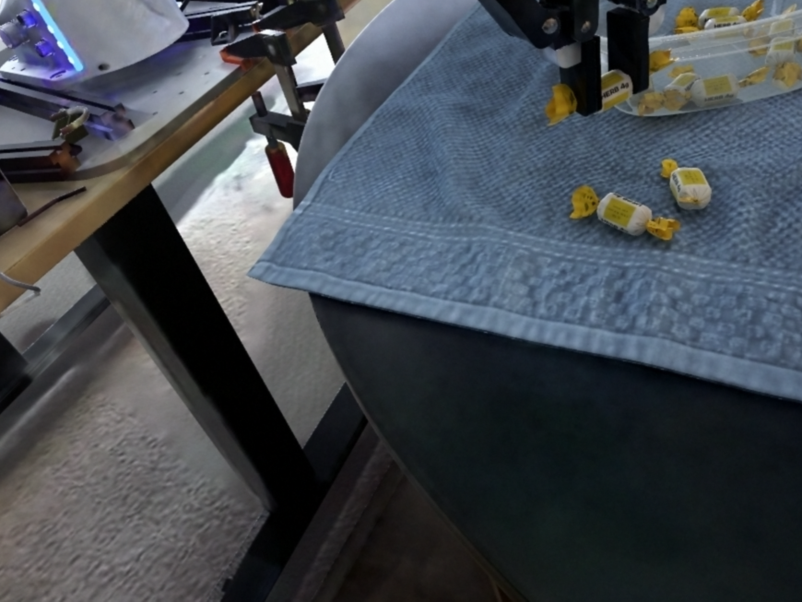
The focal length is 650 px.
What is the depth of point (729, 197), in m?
0.32
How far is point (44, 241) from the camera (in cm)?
50.4
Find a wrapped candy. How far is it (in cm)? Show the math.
Location: (629, 212)
Opposite edges: (571, 199), (678, 229)
Size in the image = √((678 - 571)² + (229 - 199)²) = 111 px
Real size ≈ 5.5 cm
Distance = focal length × real size / size in the image = 650 × 5.5 / 111 = 32.2 cm
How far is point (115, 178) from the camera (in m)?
0.56
